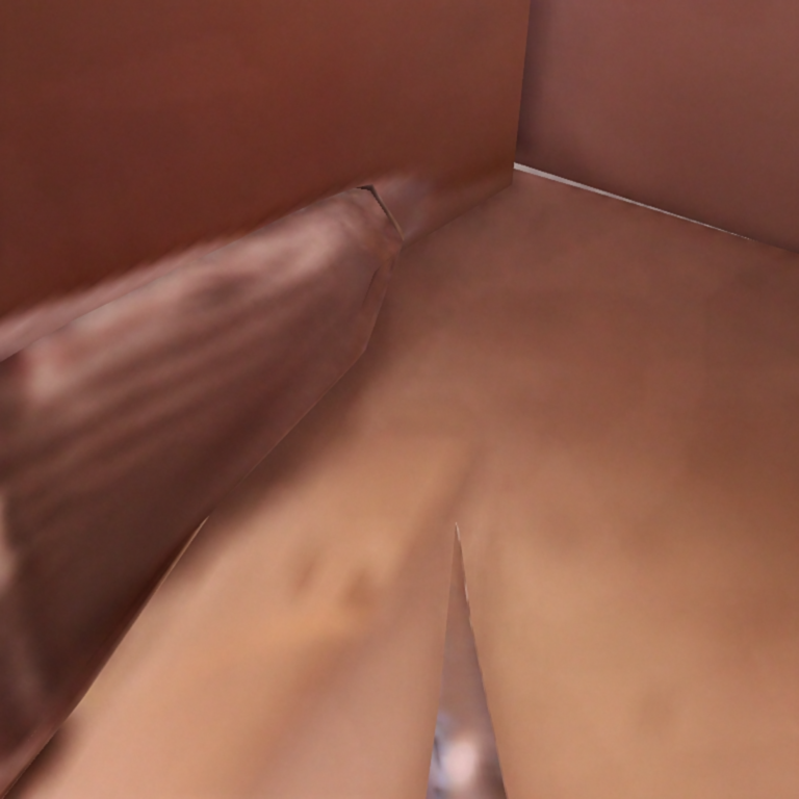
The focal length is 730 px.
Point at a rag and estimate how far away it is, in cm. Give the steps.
Pixel: (200, 343)
Edges: (15, 353), (212, 512)
Apparent size = sqrt((212 - 15)**2 + (512 - 353)**2) = 253 px
Actual size ~ 5.8 cm
Distance = focal length * actual size / apparent size = 730 * 5.8 / 253 = 16.7 cm
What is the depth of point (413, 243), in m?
0.23
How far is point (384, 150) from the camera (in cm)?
19.1
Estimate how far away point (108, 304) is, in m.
0.17
